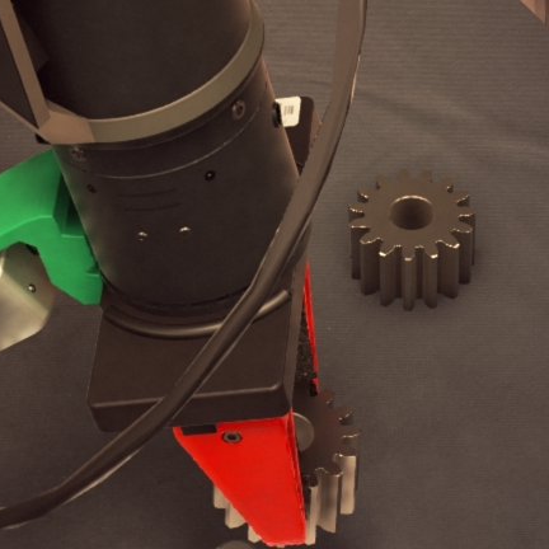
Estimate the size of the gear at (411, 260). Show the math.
Actual size ≈ 4.4 cm
Edges: (411, 179), (411, 309)
Size in the image = 309 - 179 = 130 px
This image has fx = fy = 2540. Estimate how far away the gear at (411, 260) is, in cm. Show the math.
Depth = focal length * actual size / size in the image = 2540 * 4.4 / 130 = 86.0 cm
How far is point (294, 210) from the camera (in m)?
0.530
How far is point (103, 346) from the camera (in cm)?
64.6
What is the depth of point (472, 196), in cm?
88.0
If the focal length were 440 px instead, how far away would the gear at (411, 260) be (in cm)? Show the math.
Depth = focal length * actual size / size in the image = 440 * 4.4 / 130 = 14.9 cm
